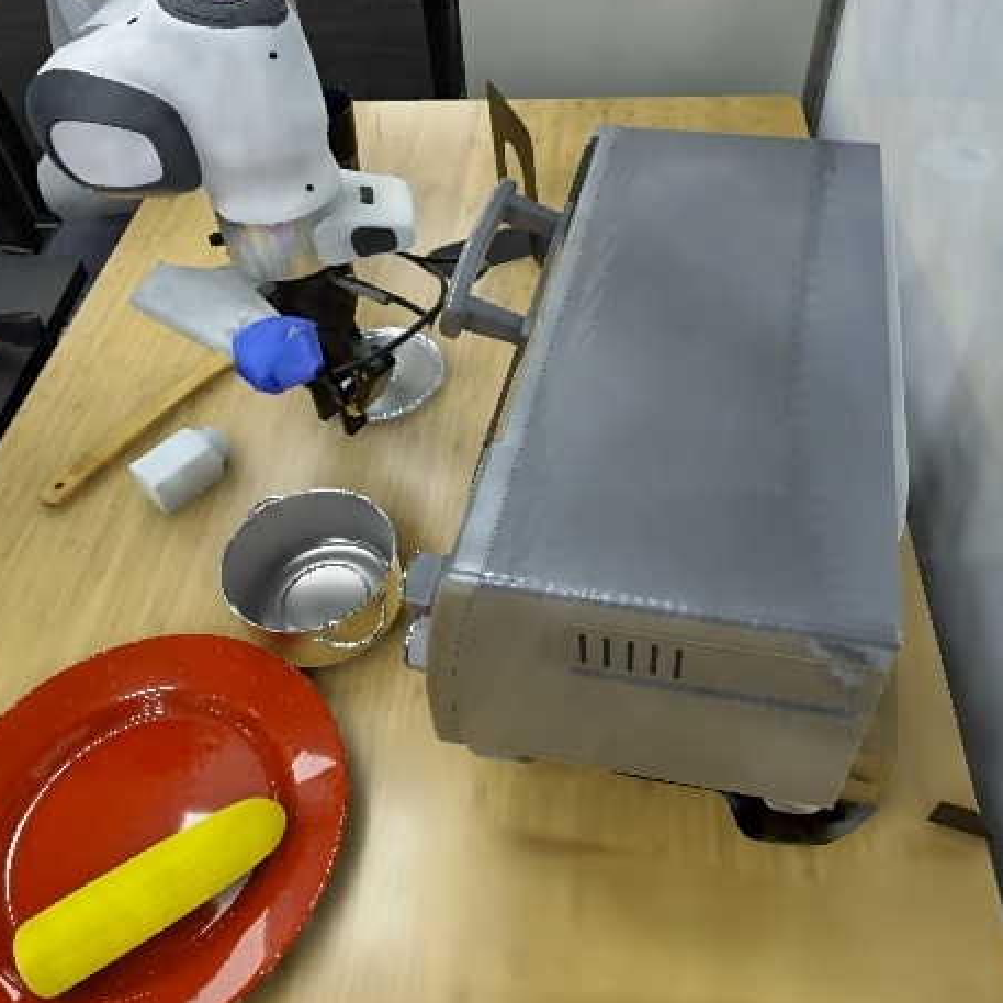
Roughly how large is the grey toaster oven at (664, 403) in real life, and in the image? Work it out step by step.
True span ≈ 40.7 cm
Edges: (639, 774), (684, 129)
Span in the image = sqrt((684 - 639)^2 + (774 - 129)^2) = 647 px
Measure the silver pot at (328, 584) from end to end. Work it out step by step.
True span ≈ 11.9 cm
Edges: (221, 594), (399, 563)
Span in the image = sqrt((399 - 221)^2 + (594 - 563)^2) = 181 px
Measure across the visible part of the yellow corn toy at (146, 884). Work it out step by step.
True span ≈ 4.1 cm
Edges: (131, 860), (171, 923)
Span in the image = sqrt((171 - 131)^2 + (923 - 860)^2) = 75 px
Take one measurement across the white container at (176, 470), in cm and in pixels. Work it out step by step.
True span ≈ 7.5 cm
Edges: (144, 493), (225, 436)
Span in the image = sqrt((225 - 144)^2 + (493 - 436)^2) = 99 px
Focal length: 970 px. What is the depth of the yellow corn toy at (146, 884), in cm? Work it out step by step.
Distance = focal length * true span / span in the image = 970 * 4.1 / 75 = 53.0 cm
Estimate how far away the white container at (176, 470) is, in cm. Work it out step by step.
Distance = focal length * true span / span in the image = 970 * 7.5 / 99 = 73.5 cm
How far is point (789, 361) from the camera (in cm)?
50.0
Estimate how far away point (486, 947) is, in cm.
54.4
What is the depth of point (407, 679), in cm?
66.0
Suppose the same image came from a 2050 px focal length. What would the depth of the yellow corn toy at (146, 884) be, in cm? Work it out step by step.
Distance = focal length * true span / span in the image = 2050 * 4.1 / 75 = 112.1 cm
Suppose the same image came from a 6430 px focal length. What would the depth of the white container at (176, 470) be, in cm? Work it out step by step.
Distance = focal length * true span / span in the image = 6430 * 7.5 / 99 = 487.1 cm
